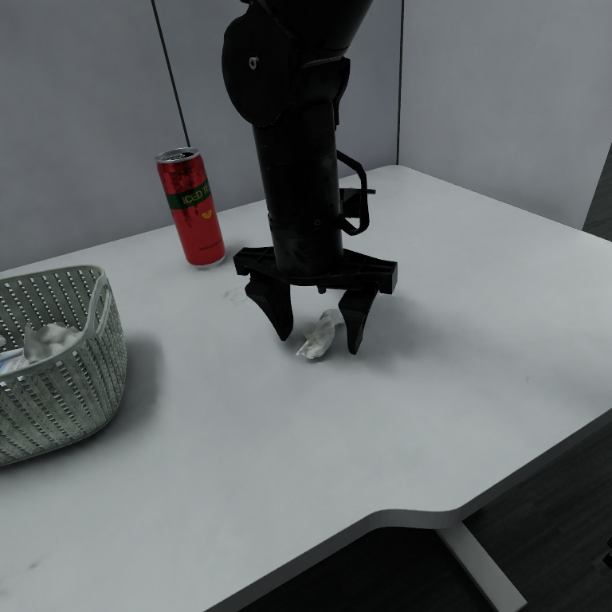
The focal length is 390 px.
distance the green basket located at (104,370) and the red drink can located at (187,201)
249 mm
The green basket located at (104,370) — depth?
316 mm
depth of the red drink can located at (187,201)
485 mm
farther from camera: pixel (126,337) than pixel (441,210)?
no
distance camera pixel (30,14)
479 mm
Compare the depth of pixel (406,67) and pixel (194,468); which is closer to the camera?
pixel (194,468)
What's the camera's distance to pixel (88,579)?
243 mm
